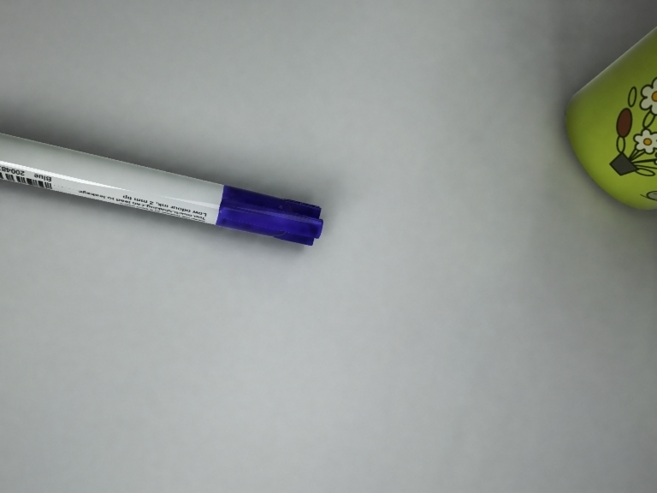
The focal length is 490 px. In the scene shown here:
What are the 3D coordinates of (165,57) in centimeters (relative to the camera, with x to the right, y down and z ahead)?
(-6.8, -7.9, 20.5)

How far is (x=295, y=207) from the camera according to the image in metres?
0.18

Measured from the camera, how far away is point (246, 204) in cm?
17.1

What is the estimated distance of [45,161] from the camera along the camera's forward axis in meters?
0.16

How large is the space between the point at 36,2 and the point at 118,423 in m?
0.17

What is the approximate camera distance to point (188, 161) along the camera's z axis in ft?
0.63

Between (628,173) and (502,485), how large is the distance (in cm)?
17.3

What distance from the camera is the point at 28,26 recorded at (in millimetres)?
189

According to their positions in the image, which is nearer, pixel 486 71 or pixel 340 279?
pixel 340 279

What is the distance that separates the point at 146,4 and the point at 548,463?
25.7 cm

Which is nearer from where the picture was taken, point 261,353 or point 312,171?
point 261,353

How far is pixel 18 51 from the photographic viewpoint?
0.602 ft

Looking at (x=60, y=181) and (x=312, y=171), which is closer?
(x=60, y=181)

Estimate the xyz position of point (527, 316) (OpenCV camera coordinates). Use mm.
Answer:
(91, 32, 222)

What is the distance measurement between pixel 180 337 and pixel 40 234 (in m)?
0.06

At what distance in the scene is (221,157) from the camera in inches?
7.77

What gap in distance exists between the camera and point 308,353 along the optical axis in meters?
0.18
